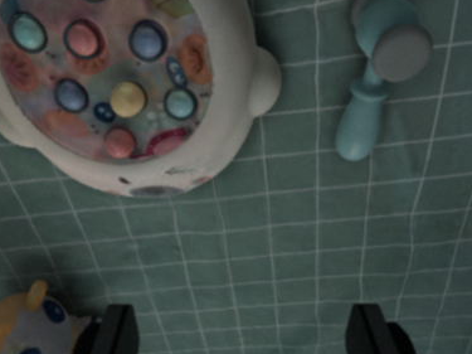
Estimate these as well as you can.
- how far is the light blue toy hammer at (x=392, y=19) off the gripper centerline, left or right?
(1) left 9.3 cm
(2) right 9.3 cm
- 2
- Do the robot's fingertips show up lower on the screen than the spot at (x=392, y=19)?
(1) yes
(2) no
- 1
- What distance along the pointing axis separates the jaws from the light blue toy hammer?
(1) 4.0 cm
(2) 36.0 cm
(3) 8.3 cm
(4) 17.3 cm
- 4
